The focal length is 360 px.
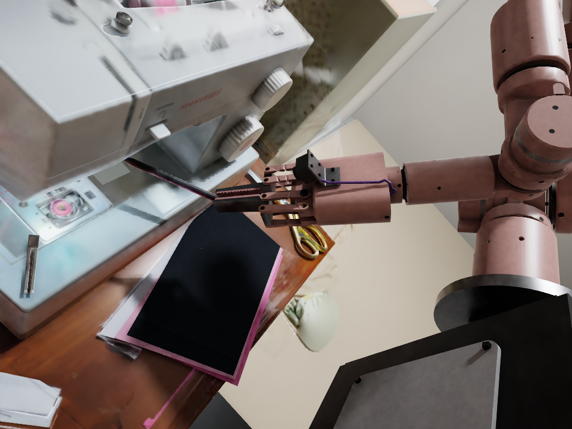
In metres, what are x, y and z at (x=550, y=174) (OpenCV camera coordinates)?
(0.241, -0.037, 0.330)

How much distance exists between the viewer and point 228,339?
19.78 inches

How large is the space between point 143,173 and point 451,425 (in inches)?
16.41

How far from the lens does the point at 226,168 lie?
1.804 feet

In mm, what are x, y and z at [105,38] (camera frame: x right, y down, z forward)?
(-131, -128, 264)

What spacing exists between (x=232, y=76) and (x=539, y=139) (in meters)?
0.28

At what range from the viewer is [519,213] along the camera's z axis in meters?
0.47

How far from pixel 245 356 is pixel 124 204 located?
263 millimetres

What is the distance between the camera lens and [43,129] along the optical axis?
8.73 inches

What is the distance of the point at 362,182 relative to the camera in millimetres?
386

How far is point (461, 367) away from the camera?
304 millimetres

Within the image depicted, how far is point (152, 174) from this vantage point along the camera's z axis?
412 mm

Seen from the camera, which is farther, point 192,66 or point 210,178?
point 210,178

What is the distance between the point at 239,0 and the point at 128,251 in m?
0.31

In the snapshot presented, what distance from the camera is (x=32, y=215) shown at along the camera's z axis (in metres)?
0.36

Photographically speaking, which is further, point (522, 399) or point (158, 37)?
point (158, 37)

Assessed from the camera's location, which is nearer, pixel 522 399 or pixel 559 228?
pixel 522 399
